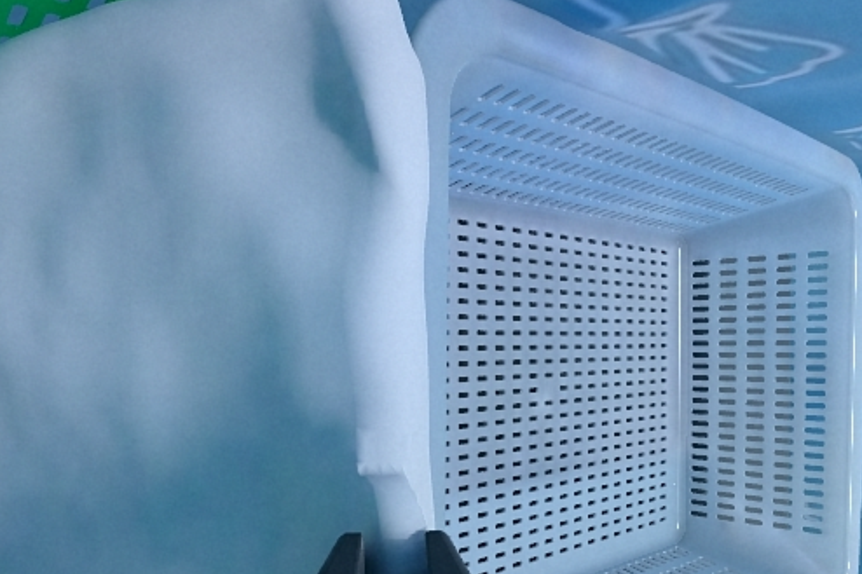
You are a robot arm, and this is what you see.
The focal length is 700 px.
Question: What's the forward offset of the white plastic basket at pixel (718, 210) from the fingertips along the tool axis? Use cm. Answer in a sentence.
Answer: The approach-axis offset between the TCP and the white plastic basket at pixel (718, 210) is 30.6cm.

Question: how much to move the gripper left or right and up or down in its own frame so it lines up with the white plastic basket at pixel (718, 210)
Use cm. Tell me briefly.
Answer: It's 18.5cm right and 5.2cm down.

